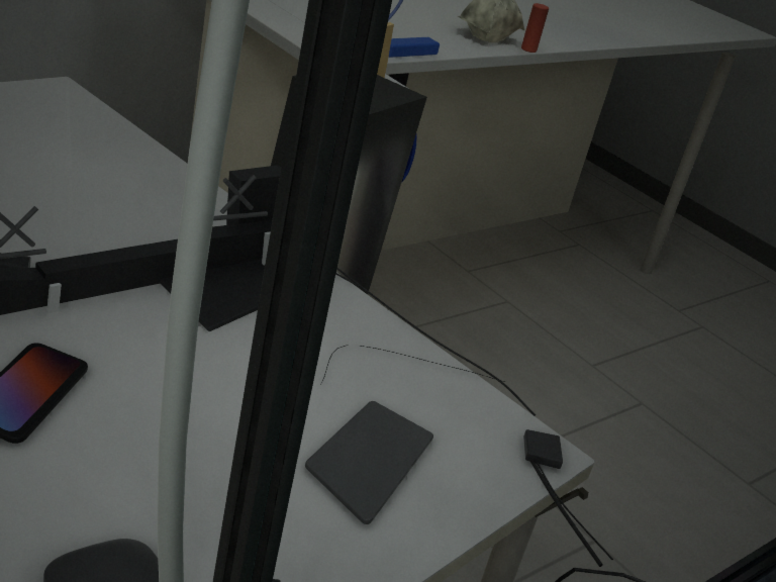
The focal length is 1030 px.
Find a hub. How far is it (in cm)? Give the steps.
Location: (551, 454)
Opposite edges: (524, 445), (561, 452)
Size in the image = √((561 − 524)² + (452 − 445)²) = 38 px
Actual size ≈ 4.2 cm
Distance = focal length × actual size / size in the image = 1030 × 4.2 / 38 = 113.8 cm
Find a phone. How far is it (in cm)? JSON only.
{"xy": [39, 385], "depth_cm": 107.6}
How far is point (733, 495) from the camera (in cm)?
236.6
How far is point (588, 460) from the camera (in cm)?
117.3
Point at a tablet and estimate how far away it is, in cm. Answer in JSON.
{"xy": [379, 453], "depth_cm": 109.6}
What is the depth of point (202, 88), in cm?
36.5
